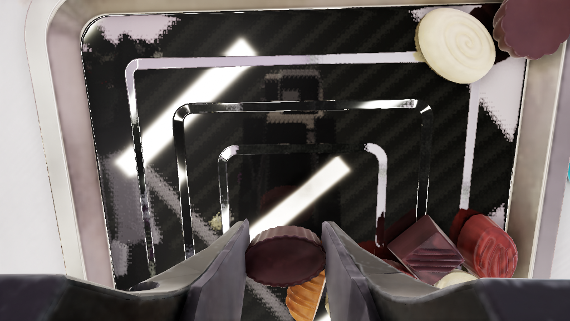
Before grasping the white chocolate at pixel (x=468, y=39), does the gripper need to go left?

No

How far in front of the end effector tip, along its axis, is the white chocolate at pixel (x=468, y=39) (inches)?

2.1 in

